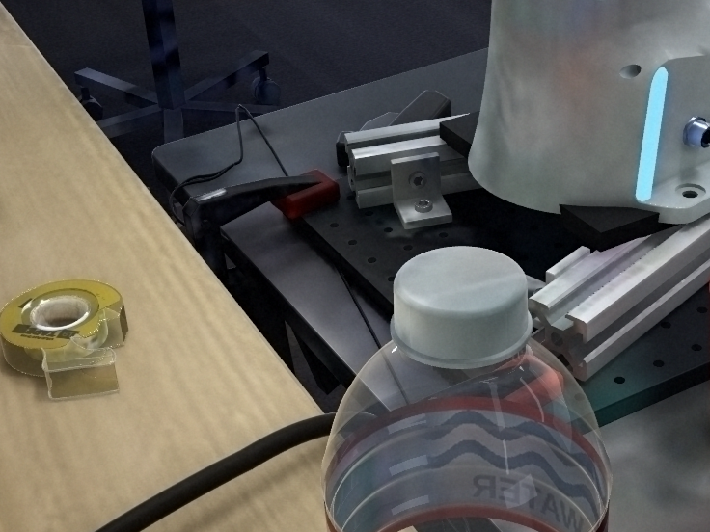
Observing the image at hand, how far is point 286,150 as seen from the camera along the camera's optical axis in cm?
96.6

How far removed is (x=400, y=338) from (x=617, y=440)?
426 millimetres

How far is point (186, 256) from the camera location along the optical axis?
0.66 m

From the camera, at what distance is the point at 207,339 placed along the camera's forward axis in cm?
59.1

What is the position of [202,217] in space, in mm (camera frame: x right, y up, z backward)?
(-95, 30, -824)

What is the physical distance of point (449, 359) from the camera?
26.0 centimetres

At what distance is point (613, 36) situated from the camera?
0.70m

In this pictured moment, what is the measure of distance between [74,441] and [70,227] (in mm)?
182

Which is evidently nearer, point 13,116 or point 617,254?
point 617,254

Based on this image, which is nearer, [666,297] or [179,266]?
[179,266]

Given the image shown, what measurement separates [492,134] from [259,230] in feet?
0.61

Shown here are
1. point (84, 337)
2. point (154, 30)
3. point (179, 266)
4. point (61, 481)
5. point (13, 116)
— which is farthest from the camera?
point (154, 30)

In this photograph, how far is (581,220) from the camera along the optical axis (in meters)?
0.73

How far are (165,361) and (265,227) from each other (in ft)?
1.00

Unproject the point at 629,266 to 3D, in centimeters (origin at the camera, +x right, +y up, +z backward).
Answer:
(15.1, 0.0, -72.6)

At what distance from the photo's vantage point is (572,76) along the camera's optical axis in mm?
715

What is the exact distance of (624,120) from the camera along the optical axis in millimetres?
714

